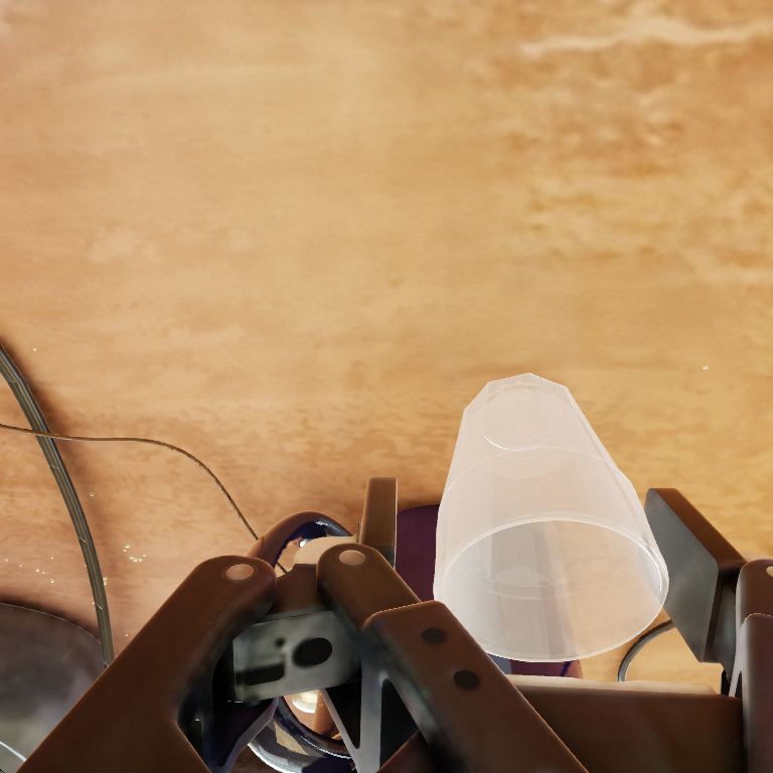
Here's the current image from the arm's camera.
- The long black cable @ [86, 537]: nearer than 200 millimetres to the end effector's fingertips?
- yes
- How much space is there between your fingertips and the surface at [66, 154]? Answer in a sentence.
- Measured from the fingertips, the surface at [66, 154] is 139 millimetres away.
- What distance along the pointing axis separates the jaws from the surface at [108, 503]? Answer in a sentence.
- For the fingertips to be even with the surface at [108, 503], the arm must advance 57 millimetres.
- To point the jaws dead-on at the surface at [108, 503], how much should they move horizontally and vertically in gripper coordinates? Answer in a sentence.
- To center the surface at [108, 503] on the tool axis, the gripper moves 128 millimetres to the left and 27 millimetres down.
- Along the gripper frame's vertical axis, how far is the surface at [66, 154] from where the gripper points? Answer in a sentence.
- The gripper's vertical error to the surface at [66, 154], expressed in its own frame, is 84 millimetres up.
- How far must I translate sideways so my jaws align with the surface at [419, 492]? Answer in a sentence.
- Lining my fingers up with the surface at [419, 492] takes a sideways move of 22 millimetres to the left.
